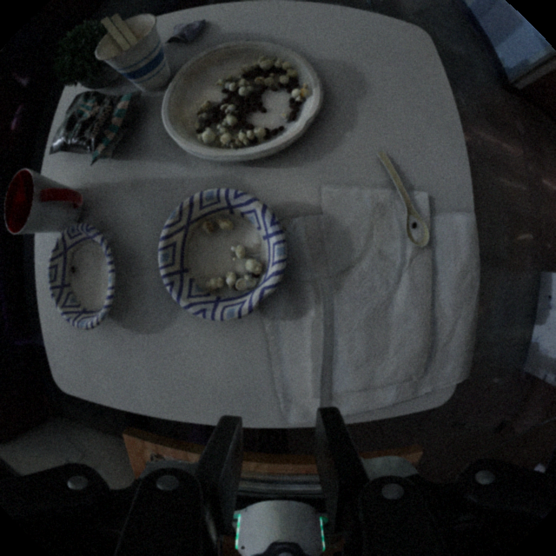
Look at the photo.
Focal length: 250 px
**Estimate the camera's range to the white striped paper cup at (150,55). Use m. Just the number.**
0.198

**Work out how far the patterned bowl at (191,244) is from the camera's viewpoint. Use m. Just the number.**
0.298

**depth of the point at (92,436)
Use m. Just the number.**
0.571

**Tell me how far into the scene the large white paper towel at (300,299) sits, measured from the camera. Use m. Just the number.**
0.304

